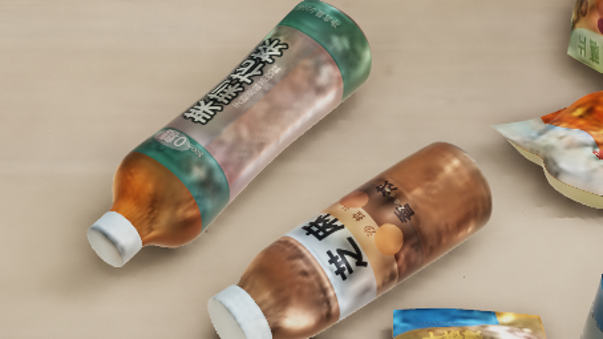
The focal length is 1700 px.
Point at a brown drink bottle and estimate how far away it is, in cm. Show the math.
Position in the image: (295, 266)
Endpoints: (260, 310), (482, 169)
Size in the image = √((482 − 260)² + (310 − 169)²) = 263 px
Real size ≈ 16.0 cm
Distance from the camera = focal length × real size ÷ size in the image = 1700 × 16.0 ÷ 263 = 103.4 cm
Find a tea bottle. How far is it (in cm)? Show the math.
Position in the image: (154, 194)
Endpoints: (208, 90), (272, 159)
Size in the image = √((272 − 208)² + (159 − 90)²) = 94 px
Real size ≈ 5.8 cm
Distance from the camera = focal length × real size ÷ size in the image = 1700 × 5.8 ÷ 94 = 104.9 cm
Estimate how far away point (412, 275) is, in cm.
102.6
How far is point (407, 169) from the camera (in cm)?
100.4
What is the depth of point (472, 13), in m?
1.167
